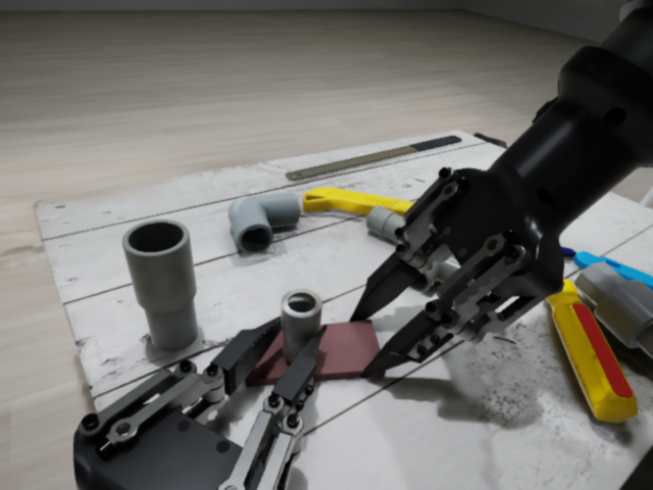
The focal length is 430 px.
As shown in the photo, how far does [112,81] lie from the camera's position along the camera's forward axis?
4.437 feet

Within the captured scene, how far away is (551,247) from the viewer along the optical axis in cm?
20.0

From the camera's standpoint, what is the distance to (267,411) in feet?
0.614

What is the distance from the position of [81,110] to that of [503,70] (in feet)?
5.293

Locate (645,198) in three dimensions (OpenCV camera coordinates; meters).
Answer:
(0.502, -0.073, 0.680)

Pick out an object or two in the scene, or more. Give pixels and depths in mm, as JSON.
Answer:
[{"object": "gray pipe fitting", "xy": [309, 306], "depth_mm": 251}, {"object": "saw blade", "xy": [427, 144], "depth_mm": 553}, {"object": "gray pipe elbow", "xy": [282, 209], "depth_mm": 367}]

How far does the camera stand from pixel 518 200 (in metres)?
0.207

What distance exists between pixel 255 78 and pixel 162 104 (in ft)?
1.286

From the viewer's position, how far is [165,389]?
0.198 metres

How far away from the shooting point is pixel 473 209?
0.765 feet

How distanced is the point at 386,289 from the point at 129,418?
16.0cm

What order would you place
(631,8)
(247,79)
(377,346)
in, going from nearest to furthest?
(631,8) → (377,346) → (247,79)

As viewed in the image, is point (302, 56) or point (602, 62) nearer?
point (602, 62)

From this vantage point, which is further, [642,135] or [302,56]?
[302,56]

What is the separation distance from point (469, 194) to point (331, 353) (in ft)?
0.409

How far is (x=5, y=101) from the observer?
45.34 inches

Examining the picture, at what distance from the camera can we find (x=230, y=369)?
0.212m

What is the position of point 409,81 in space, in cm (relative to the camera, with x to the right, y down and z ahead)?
(30.9, -60.8, 160.3)
